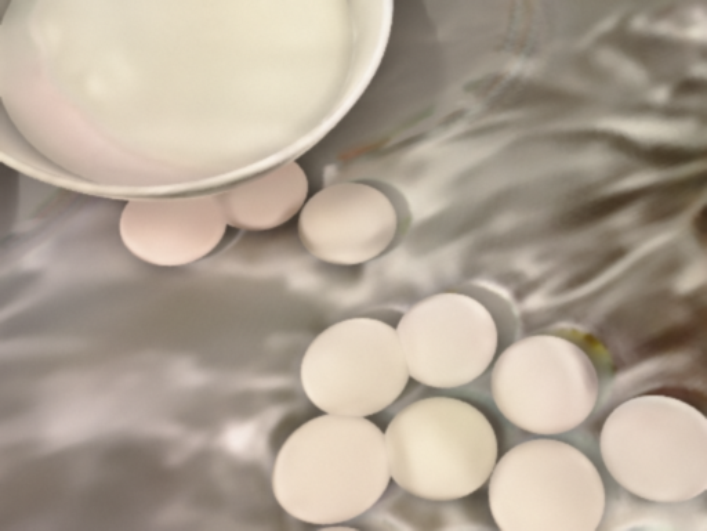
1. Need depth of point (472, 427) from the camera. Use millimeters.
About 223 millimeters
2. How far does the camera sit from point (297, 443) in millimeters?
About 220 millimeters
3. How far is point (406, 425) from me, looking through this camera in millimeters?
About 222 millimeters
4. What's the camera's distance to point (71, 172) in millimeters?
About 235 millimeters
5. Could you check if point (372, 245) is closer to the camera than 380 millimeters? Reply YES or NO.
YES
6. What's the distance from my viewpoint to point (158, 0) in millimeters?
About 260 millimeters
